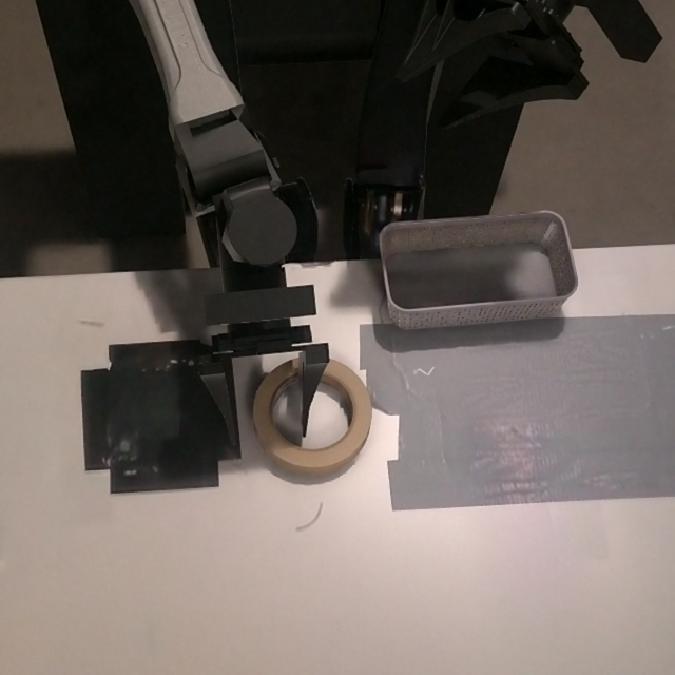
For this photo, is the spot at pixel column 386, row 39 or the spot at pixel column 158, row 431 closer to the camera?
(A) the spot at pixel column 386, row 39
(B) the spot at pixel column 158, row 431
(B) the spot at pixel column 158, row 431
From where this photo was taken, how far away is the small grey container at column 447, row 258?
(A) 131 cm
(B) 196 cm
(A) 131 cm
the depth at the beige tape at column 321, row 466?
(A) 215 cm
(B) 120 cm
(B) 120 cm
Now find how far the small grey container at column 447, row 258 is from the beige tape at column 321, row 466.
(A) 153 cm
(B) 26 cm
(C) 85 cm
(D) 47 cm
(B) 26 cm
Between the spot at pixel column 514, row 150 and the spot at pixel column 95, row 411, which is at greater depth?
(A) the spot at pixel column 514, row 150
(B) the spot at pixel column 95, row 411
(A) the spot at pixel column 514, row 150
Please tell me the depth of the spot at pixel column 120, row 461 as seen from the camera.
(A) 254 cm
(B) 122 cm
(B) 122 cm
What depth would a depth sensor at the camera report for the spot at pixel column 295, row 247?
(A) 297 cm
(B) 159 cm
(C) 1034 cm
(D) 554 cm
(B) 159 cm
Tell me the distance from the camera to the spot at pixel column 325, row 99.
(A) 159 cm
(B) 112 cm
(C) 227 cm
(C) 227 cm
